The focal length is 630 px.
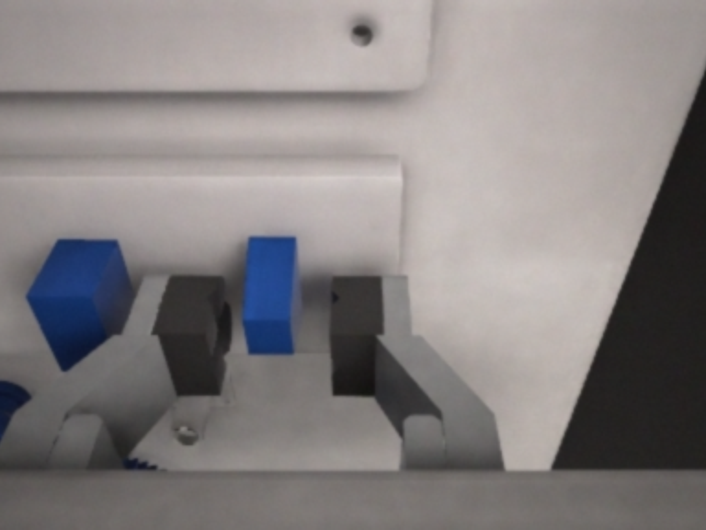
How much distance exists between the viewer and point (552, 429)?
0.179 m

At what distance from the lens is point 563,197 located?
0.408 feet

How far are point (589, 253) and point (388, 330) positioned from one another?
2.12 inches

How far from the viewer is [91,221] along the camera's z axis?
12.0cm

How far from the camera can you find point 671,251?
142mm

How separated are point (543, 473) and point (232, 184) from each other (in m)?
0.071

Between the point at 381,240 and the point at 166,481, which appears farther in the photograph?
the point at 381,240

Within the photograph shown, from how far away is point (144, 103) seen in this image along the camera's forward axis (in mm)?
112

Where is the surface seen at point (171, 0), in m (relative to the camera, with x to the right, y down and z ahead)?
(-0.027, -0.039, 0.092)

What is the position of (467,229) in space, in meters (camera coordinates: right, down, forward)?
(0.024, -0.007, 0.130)

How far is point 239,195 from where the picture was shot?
0.115m

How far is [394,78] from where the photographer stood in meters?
0.100

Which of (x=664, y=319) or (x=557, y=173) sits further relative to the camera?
(x=664, y=319)

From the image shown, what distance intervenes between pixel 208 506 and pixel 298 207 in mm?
58

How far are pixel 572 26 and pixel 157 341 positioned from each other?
8.7 centimetres

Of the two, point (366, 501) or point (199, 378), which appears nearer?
point (366, 501)

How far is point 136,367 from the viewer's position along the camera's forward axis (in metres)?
0.105
